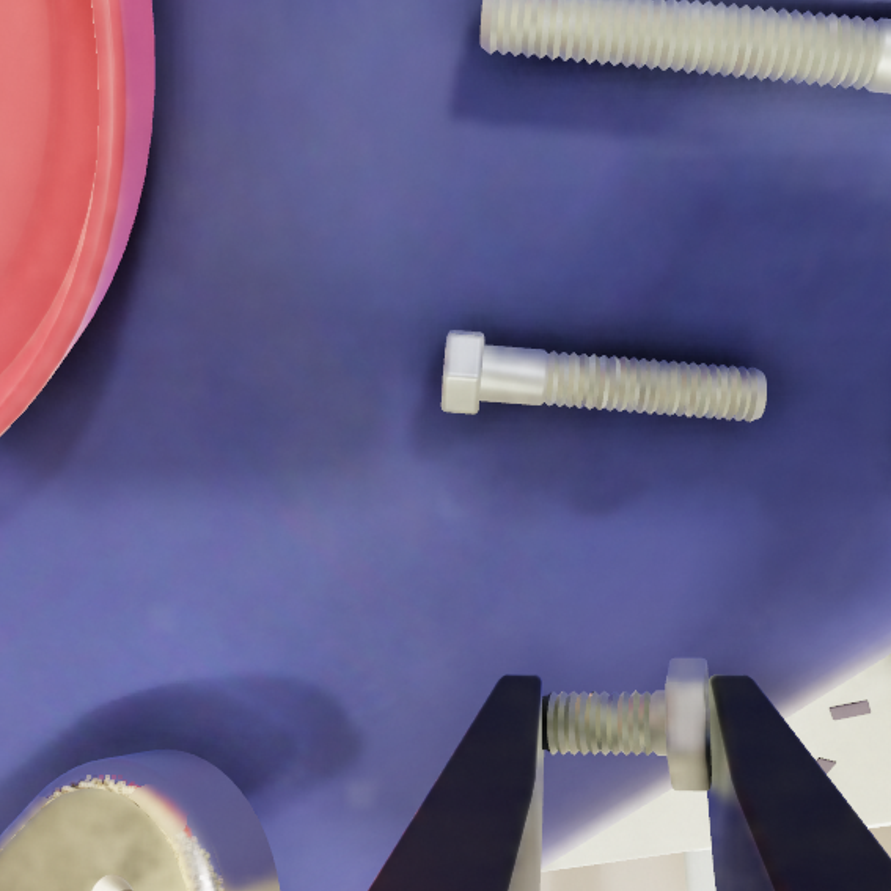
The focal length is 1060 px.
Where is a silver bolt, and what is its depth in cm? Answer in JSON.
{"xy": [663, 720], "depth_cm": 9.7}
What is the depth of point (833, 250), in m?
0.100
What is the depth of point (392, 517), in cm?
12.1
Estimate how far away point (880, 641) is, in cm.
13.7
